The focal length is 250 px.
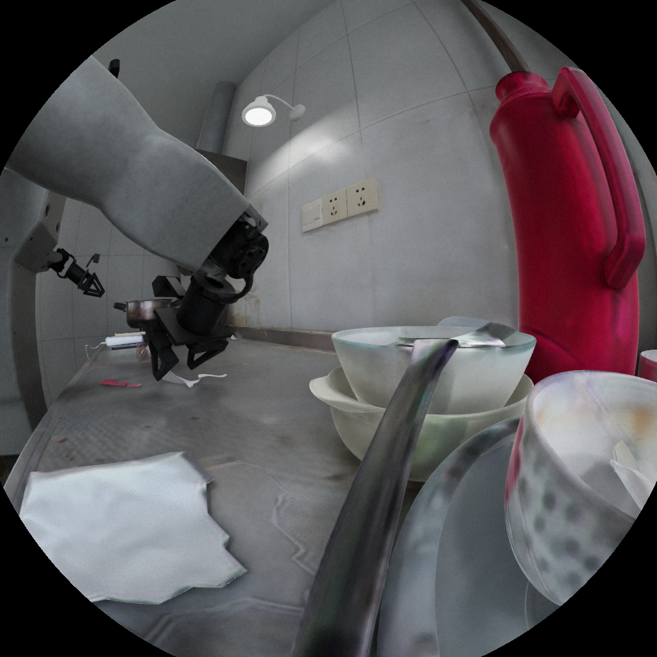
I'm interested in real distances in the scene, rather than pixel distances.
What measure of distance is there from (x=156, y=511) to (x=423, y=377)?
15.1 centimetres

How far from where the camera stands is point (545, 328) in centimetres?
13.2

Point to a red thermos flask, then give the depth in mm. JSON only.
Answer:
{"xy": [583, 315], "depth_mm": 103}

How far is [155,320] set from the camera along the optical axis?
10.75 inches

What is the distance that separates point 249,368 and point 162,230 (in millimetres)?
341

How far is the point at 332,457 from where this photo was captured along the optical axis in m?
0.169

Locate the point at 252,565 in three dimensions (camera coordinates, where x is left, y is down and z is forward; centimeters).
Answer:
(3.3, 10.4, 7.1)

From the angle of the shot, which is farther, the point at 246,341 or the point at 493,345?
the point at 246,341

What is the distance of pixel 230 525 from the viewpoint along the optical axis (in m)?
0.095

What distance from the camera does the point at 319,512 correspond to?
0.111 m

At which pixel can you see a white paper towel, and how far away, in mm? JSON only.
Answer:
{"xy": [146, 541], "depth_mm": 64}

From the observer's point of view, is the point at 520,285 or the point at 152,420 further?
the point at 152,420

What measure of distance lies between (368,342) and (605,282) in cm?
21.2

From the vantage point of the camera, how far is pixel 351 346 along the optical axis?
0.464ft

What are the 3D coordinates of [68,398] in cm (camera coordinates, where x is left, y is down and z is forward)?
(36.9, 10.0, 20.5)

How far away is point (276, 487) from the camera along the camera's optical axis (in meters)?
0.132

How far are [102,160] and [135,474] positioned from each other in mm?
210

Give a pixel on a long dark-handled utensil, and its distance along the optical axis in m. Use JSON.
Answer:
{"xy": [332, 596], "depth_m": 0.026}

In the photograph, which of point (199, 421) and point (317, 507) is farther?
point (199, 421)

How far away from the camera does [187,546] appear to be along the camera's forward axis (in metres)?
0.071
